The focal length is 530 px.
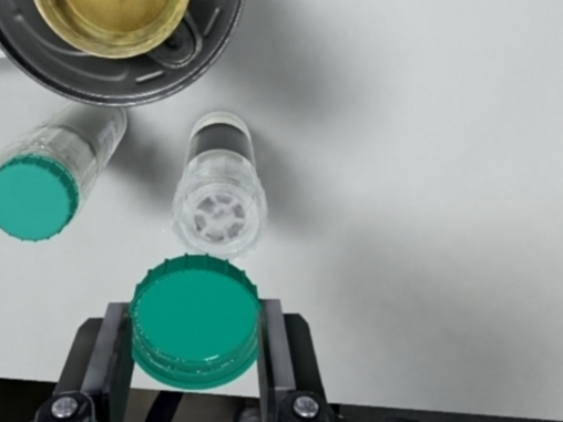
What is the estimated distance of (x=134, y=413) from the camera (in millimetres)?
818

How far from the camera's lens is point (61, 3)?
130 millimetres

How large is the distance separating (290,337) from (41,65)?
103 millimetres

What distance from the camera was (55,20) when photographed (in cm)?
12.5

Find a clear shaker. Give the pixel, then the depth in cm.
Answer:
[226,217], 25.0 cm

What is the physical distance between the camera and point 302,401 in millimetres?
117

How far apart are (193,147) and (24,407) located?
68.6 cm

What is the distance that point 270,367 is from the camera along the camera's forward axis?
13.1 cm

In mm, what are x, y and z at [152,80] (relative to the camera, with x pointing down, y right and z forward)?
(-38, -37, 146)

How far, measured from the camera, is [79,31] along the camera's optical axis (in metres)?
0.13

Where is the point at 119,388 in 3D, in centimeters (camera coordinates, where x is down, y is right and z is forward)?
(4.4, -4.1, 13.3)

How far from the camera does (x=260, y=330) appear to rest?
0.14 m

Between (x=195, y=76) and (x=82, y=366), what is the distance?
0.266 ft

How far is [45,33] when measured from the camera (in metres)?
0.14
